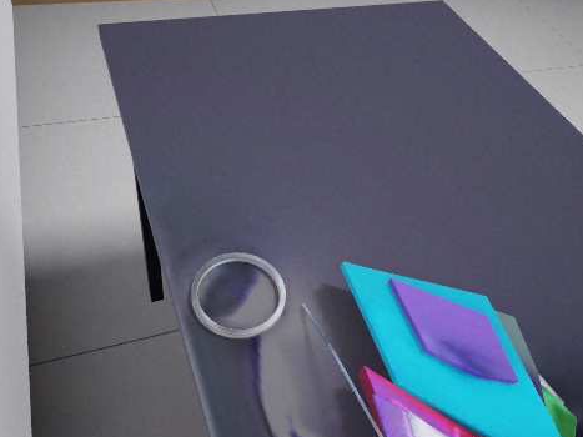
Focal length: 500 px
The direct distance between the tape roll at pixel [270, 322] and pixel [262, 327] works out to 8 mm.
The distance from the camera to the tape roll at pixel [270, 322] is 437 mm.
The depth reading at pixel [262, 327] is 432 mm.
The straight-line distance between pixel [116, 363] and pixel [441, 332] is 897 mm.
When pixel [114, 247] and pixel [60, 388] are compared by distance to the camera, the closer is pixel [60, 388].
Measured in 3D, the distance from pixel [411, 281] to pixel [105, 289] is 964 mm.
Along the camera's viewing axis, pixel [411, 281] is 447 mm out.
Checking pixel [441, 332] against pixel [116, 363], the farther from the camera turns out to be pixel [116, 363].
